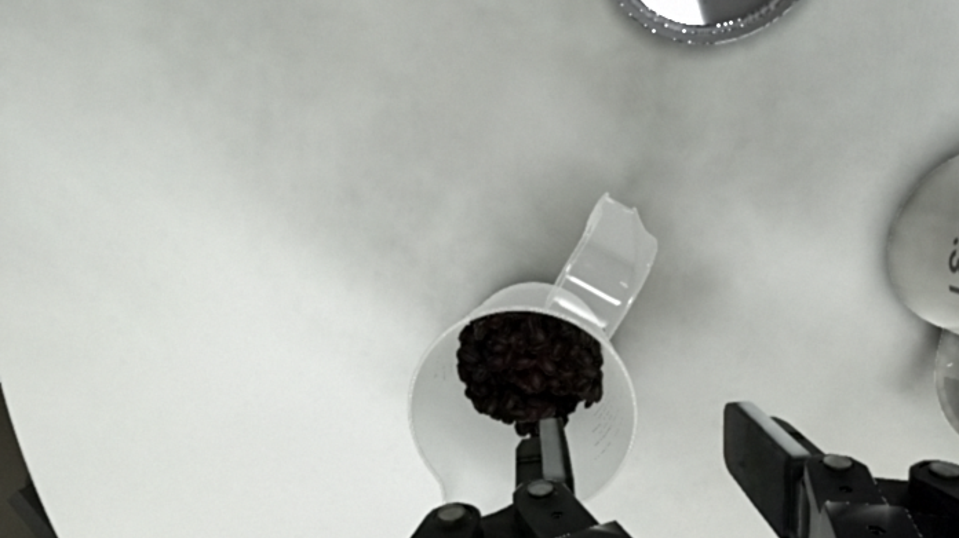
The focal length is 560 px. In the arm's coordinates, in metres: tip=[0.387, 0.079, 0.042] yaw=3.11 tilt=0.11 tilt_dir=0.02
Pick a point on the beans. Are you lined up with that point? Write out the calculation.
Beans: at (500, 399)
Spot straight below the gripper: (626, 381)
Offset right in the picture ≈ -0.054 m
Offset up in the picture ≈ -0.019 m
Picture right, in the arm's axes = (cos(yaw), sin(yaw)) = (cos(3.11), sin(3.11)) = (-1.000, 0.032)
Picture up, in the arm's axes = (-sin(yaw), cos(yaw)) = (-0.032, -1.000)
Move = offset right · picture right + offset up · picture up = -0.054 · (-1.000, 0.032) + (-0.019) · (-0.032, -1.000) = (0.055, 0.017) m
Goal = tip + move = (0.387, 0.079) + (0.055, 0.017) = (0.442, 0.096) m
Distance to move = √(0.055² + 0.017²) = 0.058 m
Lined up (within 0.02 m)? 0.058 ≥ 0.02, so no
